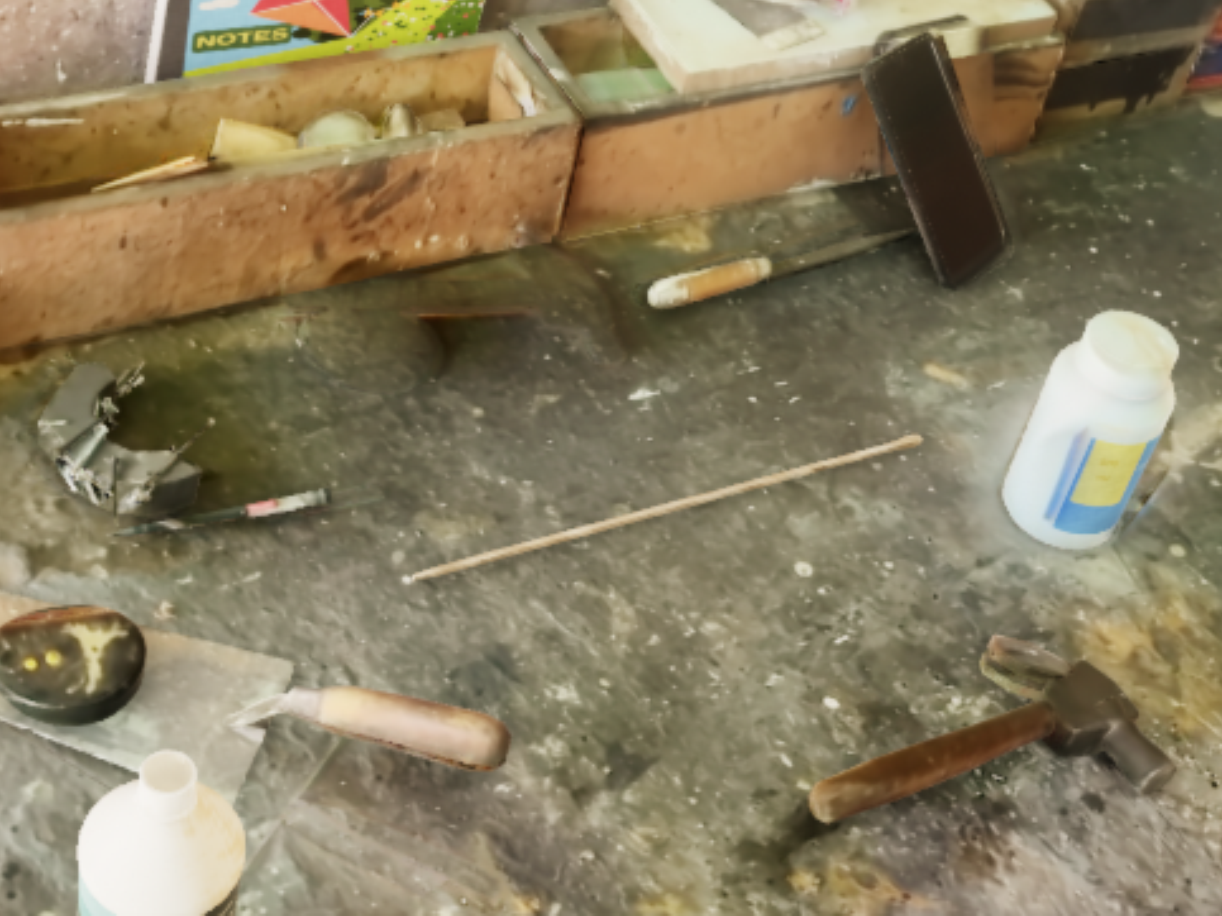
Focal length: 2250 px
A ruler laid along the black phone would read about 0.17 metres.
